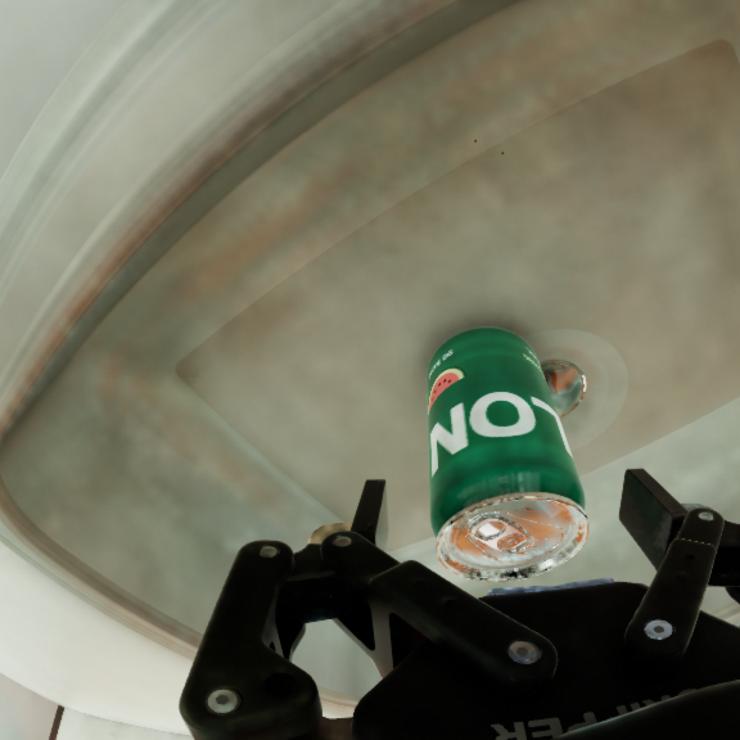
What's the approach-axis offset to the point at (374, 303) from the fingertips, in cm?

around 5.8 cm

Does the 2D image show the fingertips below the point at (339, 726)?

no

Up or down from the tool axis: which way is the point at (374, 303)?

up

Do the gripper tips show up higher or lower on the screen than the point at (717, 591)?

higher

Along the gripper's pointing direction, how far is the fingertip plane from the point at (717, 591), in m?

around 0.025 m

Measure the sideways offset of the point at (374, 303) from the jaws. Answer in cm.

left: 5.3 cm

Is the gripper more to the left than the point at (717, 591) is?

yes

